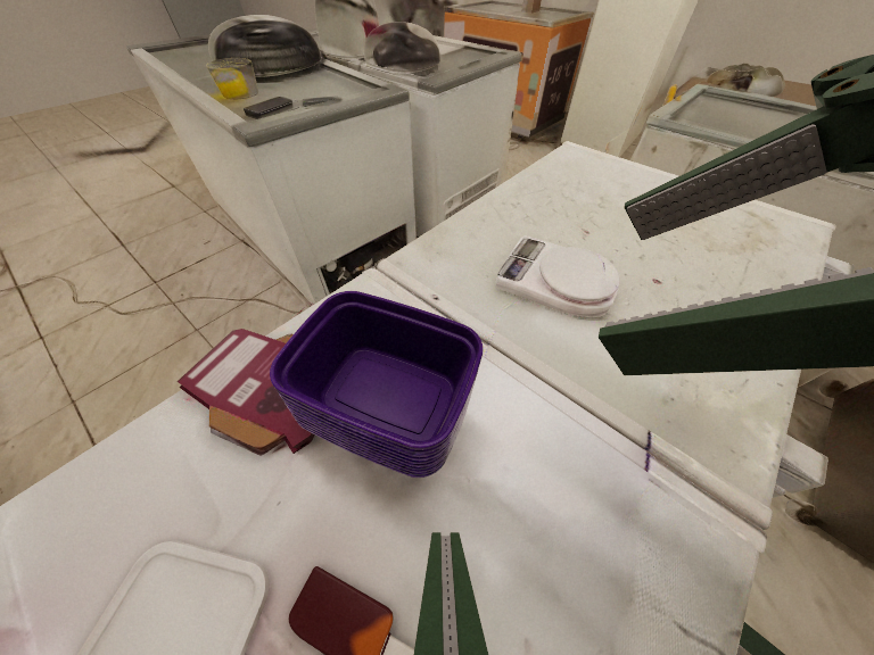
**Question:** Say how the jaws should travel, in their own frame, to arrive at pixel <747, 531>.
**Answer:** You'd move 30.4 centimeters right, 7.6 centimeters down and 16.2 centimeters forward.

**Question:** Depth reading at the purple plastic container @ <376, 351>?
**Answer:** Roughly 36.8 centimeters.

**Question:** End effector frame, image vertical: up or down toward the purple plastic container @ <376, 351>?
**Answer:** It's up.

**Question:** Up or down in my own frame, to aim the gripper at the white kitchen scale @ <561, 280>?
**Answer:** The gripper should go up.

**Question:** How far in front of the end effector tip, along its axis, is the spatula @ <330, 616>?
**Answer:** About 12.0 centimeters, forward only.

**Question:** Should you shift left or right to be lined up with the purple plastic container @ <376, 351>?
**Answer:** Should be left.

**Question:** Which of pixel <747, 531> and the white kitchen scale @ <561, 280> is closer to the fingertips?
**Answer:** Pretty sure it's pixel <747, 531>.

